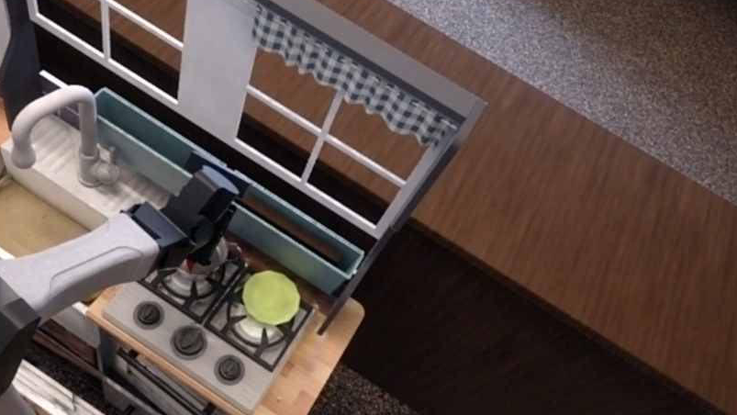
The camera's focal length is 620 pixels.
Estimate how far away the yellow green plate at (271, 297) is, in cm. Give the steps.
Physical size ~ 9.5 cm
Edges: (249, 279), (292, 316)
Size in the image = sqrt((292 - 249)**2 + (316 - 279)**2) = 57 px
Distance from the camera = focal length * physical size / size in the image = 620 * 9.5 / 57 = 103.3 cm
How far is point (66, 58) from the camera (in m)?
1.275
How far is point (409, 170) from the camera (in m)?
1.094
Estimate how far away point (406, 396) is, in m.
1.561
